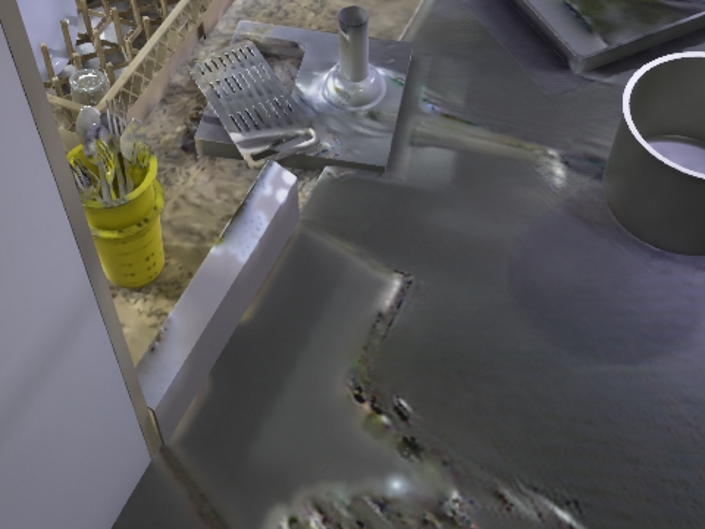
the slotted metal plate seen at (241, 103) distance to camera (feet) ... 5
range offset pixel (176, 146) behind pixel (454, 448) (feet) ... 1
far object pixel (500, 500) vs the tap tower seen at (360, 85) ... tap tower seen at (360, 85)
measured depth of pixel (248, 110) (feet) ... 5
